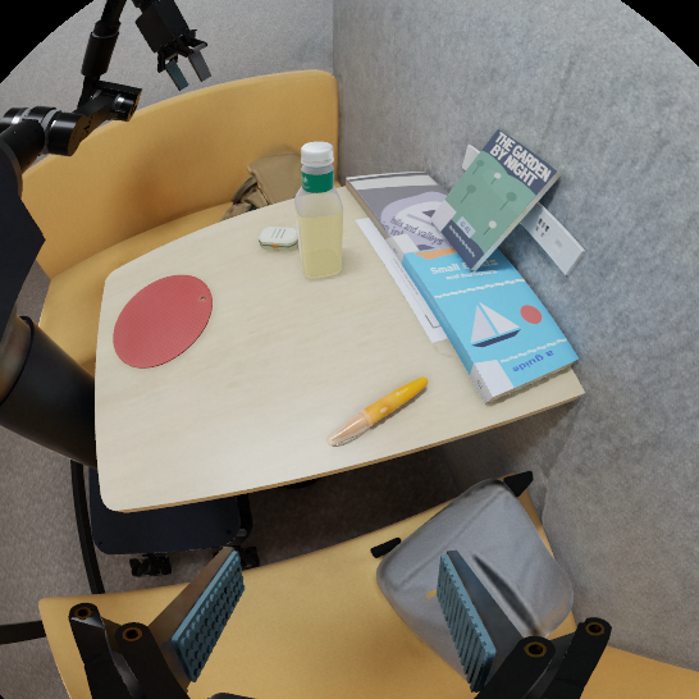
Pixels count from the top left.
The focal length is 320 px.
What's the distance from my viewpoint to the pale yellow drink bottle located at 316,210? 35.4 centimeters.
The blue book located at 511,341 — how far ahead of the fingertips along the approach axis? 28.2 centimeters.
How much approach distance remains between the fingertips and the orange pen located at 385,401? 23.4 centimeters.
